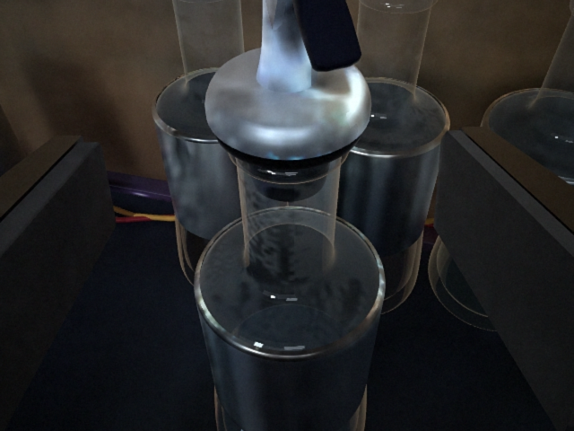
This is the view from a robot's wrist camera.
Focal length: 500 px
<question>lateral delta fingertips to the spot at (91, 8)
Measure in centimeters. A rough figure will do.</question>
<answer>Left by 9 centimeters</answer>
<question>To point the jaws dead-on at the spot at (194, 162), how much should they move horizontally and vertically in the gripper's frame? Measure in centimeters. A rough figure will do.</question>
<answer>Left by 3 centimeters; down by 4 centimeters</answer>
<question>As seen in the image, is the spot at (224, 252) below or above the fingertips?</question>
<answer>Below</answer>
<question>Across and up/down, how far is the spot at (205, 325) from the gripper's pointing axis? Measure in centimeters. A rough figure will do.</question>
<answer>Left by 2 centimeters; down by 6 centimeters</answer>
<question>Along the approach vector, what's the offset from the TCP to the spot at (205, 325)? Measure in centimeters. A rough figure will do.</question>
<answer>4 centimeters</answer>
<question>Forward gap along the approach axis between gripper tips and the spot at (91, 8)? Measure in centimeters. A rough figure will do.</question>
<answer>21 centimeters</answer>
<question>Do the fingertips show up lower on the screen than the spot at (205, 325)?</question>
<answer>No</answer>
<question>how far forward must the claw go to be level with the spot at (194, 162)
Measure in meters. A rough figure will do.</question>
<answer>0.12 meters</answer>
